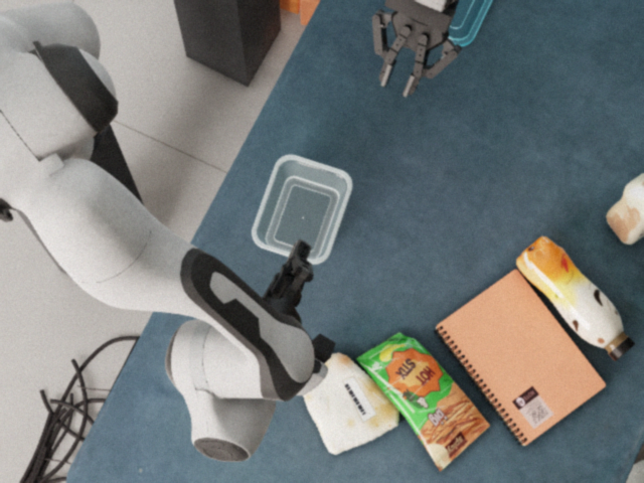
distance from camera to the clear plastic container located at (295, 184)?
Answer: about 221 cm
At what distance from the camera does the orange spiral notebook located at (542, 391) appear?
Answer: about 213 cm
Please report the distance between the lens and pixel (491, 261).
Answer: about 219 cm
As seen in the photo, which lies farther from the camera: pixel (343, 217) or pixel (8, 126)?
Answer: pixel (343, 217)
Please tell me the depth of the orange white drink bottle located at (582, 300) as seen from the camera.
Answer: about 211 cm
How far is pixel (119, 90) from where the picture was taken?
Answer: about 301 cm
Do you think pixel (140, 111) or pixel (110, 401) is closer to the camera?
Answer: pixel (110, 401)
